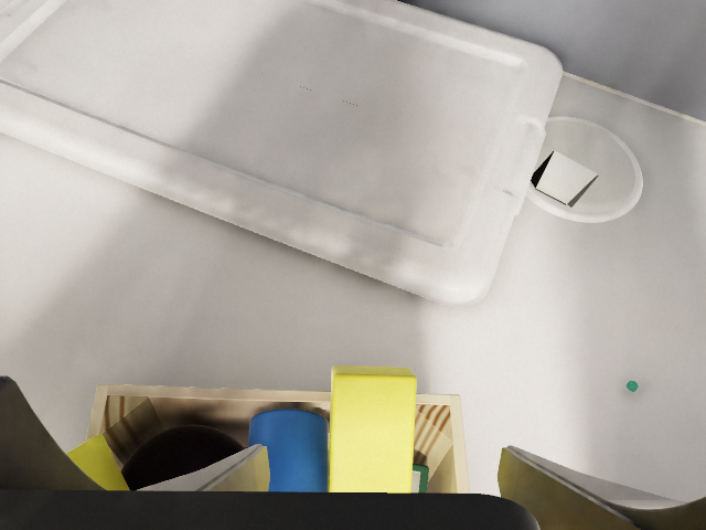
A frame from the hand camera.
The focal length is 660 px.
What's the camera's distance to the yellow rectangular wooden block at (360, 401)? 8.9 in
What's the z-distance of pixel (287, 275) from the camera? 13.3 in
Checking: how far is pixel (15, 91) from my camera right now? 14.6 in
